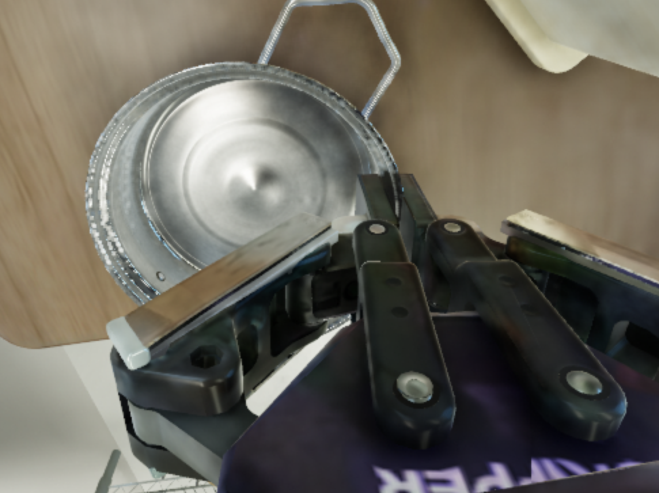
Along the camera's viewing axis, the point at [182, 292] is 9.3 cm out.
The actual distance between the point at [601, 433] and the point at [550, 198] is close to 13.7 cm.
The point at [238, 480] has a depth from the camera of 7.0 cm.
